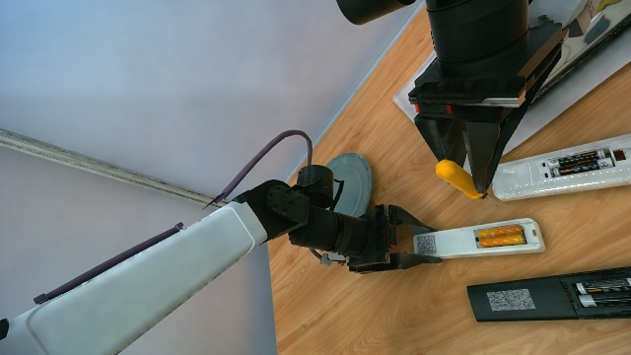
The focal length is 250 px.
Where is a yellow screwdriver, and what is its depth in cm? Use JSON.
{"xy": [453, 177], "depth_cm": 20.6}
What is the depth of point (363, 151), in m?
0.592
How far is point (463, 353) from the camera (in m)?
0.300
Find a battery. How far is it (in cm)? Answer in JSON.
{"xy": [558, 163], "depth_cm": 27.3}
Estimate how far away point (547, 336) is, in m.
0.251
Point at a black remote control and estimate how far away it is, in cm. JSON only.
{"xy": [511, 294], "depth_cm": 27.3}
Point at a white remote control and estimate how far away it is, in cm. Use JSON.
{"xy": [436, 241], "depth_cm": 35.4}
